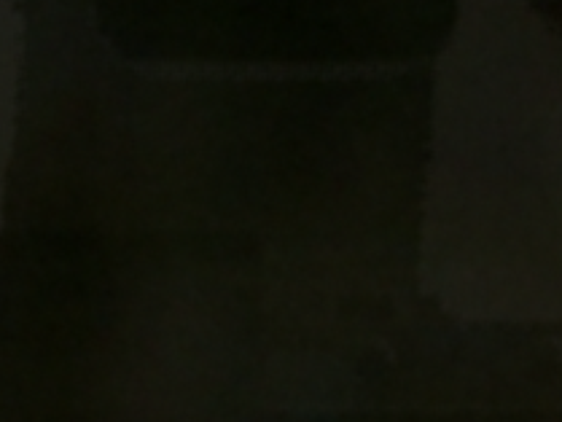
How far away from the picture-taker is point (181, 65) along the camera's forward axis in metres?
0.107

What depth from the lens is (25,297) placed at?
0.352 ft

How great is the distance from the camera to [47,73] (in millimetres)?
106

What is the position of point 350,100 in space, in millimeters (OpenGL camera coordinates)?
(4, 7, -107)

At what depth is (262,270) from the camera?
108 mm

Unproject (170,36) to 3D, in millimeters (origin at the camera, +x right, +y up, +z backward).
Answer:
(-7, 11, -106)

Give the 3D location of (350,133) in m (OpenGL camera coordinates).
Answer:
(0.004, 0.005, -0.107)

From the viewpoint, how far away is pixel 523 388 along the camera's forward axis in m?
0.109

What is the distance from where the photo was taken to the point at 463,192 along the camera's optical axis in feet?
0.354

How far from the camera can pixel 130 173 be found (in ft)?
0.351

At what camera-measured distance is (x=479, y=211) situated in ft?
0.354

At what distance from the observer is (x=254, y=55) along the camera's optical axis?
107mm
